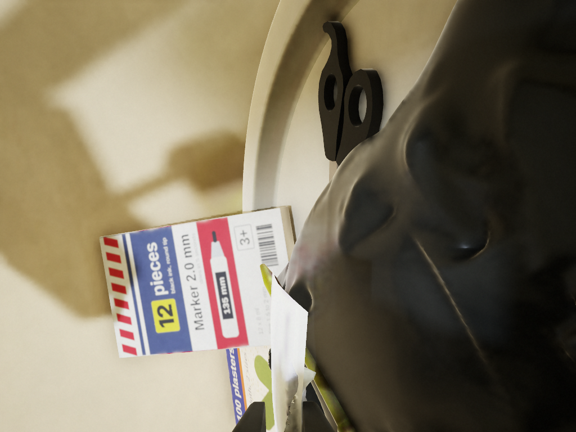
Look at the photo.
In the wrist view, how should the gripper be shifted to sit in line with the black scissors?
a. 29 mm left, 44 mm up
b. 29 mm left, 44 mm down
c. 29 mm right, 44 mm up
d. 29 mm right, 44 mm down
c. 29 mm right, 44 mm up
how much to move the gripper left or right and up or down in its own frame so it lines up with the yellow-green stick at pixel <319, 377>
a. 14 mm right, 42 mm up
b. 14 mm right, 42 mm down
b. 14 mm right, 42 mm down
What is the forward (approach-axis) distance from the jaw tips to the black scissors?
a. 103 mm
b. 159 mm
b. 159 mm
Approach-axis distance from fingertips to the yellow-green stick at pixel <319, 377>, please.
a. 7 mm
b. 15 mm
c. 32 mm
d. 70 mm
d. 70 mm
